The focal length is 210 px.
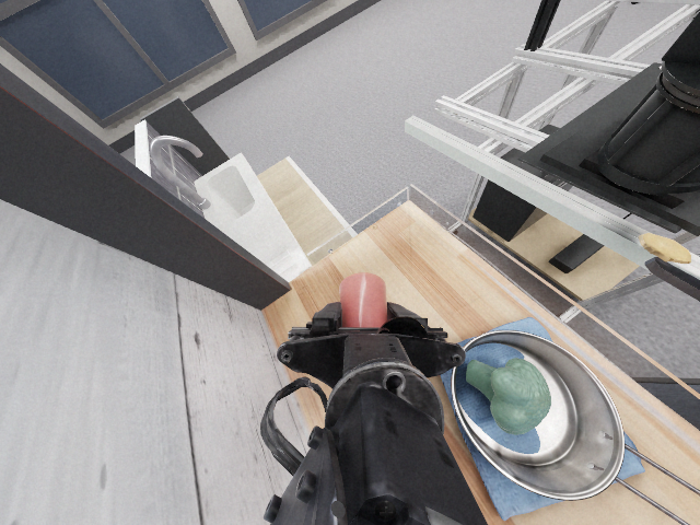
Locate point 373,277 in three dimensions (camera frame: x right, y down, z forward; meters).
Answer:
(0.020, 0.012, 0.175)

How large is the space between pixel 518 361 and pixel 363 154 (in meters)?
1.37

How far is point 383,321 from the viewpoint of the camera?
0.15m

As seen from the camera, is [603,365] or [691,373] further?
[691,373]

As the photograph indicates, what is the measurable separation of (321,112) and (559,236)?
174.4 cm

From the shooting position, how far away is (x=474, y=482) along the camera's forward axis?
0.16 metres

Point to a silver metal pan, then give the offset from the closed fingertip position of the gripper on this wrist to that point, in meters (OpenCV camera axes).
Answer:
[558,466], offset (0.131, 0.095, -0.035)

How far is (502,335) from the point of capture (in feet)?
0.55

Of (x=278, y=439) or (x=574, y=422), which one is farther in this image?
(x=574, y=422)

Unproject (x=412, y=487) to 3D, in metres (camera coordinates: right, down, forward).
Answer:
(0.012, 0.042, 0.039)

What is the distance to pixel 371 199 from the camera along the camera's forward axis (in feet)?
3.66

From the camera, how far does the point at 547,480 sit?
0.13 metres

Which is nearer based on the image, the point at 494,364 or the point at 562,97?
the point at 494,364

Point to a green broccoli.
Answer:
(516,384)

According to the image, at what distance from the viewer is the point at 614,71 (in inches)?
12.53

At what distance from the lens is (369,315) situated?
151 millimetres

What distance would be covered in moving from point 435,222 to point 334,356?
0.22 metres

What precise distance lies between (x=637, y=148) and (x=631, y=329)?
2.595ft

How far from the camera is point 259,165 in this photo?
1.52 meters
